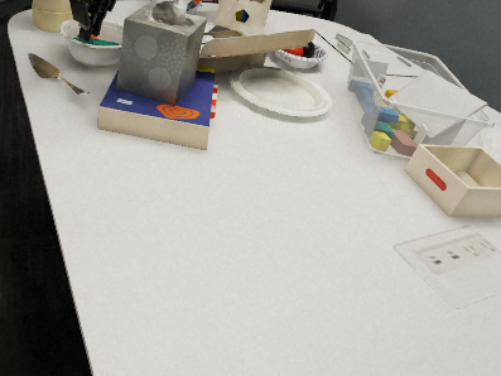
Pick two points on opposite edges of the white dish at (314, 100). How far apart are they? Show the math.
True size ~ 22.5 cm
Edge pixels: (229, 74), (330, 107)
Size in the image = sqrt((330 - 229)**2 + (107 - 74)**2) = 106 px
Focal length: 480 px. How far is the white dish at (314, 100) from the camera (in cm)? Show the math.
Distance from the camera = focal length * true size / size in the image = 480 * 22.5 / 106 = 101.9 cm
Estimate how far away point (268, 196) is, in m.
0.736
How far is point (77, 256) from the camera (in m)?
0.567
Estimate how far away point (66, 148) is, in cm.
73.8
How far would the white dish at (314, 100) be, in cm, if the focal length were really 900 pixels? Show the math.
Distance from the camera = focal length * true size / size in the image = 900 * 22.5 / 106 = 191.0 cm
